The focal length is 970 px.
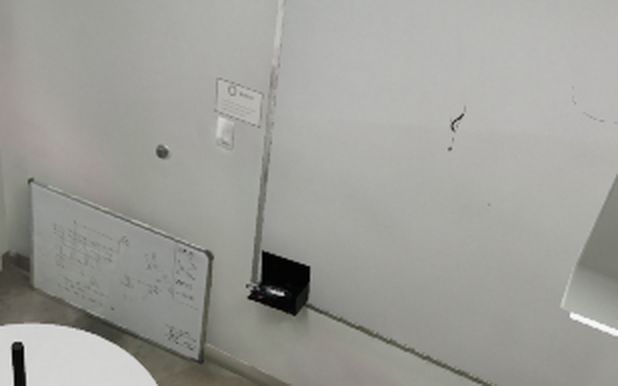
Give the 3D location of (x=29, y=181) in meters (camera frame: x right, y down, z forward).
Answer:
(-1.180, -0.048, 4.018)

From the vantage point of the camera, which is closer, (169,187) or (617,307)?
(617,307)

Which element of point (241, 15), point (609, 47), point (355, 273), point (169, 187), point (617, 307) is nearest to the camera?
point (617, 307)

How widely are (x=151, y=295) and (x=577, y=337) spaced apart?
1.71 m

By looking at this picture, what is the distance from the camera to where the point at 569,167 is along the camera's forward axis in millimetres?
2887

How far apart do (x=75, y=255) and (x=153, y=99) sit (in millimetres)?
961

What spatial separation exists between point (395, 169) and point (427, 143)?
0.16 metres

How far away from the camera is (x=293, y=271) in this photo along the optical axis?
359.2 centimetres

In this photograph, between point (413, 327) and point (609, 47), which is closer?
point (609, 47)

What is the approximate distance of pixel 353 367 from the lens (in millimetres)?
3719

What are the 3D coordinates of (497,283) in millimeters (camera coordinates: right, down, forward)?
(596, 285, 3209)

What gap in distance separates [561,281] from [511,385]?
1.606ft

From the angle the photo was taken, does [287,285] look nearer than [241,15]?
No

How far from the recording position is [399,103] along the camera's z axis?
9.955ft

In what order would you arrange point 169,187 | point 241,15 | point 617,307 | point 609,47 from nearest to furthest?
point 617,307
point 609,47
point 241,15
point 169,187

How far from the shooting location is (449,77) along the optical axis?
2912 millimetres

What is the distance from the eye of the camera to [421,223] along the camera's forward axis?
3.23m

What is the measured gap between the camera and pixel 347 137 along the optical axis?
3.19 m

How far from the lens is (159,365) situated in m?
4.04

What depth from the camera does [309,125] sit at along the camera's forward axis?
3.23 metres

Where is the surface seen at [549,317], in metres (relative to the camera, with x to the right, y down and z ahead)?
(0.749, 0.387, 3.184)

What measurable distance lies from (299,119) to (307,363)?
1.08 metres

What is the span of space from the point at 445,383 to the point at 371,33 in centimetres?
132.6
